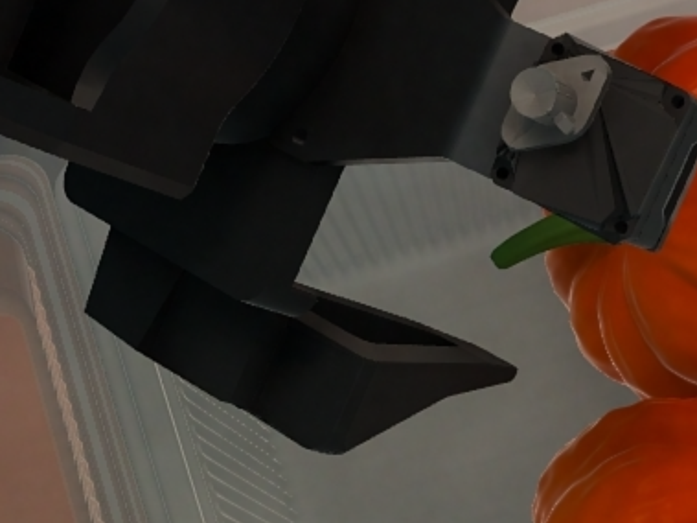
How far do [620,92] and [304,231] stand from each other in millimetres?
79

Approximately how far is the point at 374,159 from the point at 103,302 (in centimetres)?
9.2

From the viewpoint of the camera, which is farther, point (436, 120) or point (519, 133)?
point (436, 120)

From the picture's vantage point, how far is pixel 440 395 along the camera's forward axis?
1.590 feet

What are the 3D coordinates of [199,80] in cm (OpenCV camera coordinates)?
(-2.5, -3.0, 40.6)

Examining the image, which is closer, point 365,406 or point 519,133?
point 519,133

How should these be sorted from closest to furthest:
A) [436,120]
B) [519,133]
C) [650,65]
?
1. [519,133]
2. [436,120]
3. [650,65]

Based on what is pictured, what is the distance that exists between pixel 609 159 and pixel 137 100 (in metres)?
0.08

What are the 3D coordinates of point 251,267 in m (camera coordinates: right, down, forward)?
(-0.017, 0.001, 0.433)

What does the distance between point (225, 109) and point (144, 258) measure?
0.240 feet

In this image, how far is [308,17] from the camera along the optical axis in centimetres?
42.0

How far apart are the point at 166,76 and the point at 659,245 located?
85 millimetres

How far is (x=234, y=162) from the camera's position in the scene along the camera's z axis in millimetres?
442

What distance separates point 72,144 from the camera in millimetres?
397

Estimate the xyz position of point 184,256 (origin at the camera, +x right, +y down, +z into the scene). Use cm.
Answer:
(-3.0, -0.1, 44.6)

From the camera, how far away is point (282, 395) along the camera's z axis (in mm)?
461

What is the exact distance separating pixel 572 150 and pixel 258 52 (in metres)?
0.06

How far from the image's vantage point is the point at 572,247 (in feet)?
1.83

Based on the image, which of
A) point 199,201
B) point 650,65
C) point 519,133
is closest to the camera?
point 519,133

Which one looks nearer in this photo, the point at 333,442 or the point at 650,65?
the point at 333,442

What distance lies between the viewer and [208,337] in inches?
18.48

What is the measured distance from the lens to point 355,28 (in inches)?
16.71

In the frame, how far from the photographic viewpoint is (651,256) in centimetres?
52.8
